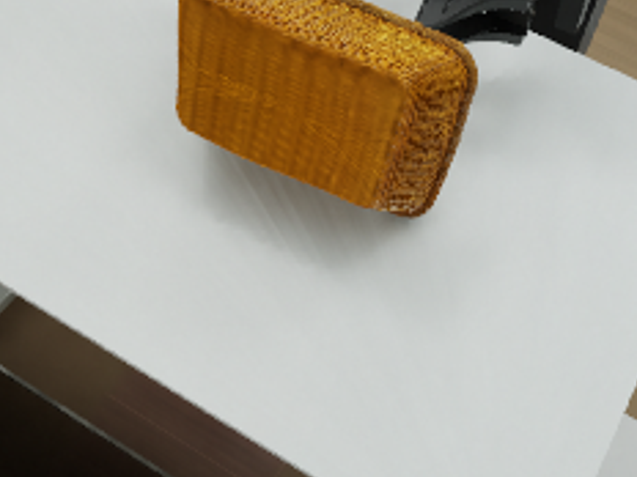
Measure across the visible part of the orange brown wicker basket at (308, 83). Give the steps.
Actual span ~ 27.8 cm
Edge pixels: (179, 25), (457, 144)
Span in pixels = sqrt((457 - 179)**2 + (144 - 25)**2) = 302 px
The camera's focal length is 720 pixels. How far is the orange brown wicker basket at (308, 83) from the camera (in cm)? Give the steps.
Distance = focal length * actual span / span in pixels = 720 * 27.8 / 302 = 66.3 cm
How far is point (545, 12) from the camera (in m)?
1.104
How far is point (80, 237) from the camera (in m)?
0.735
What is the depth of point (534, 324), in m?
0.727
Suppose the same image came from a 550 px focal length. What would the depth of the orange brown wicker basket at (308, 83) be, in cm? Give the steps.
Distance = focal length * actual span / span in pixels = 550 * 27.8 / 302 = 50.6 cm
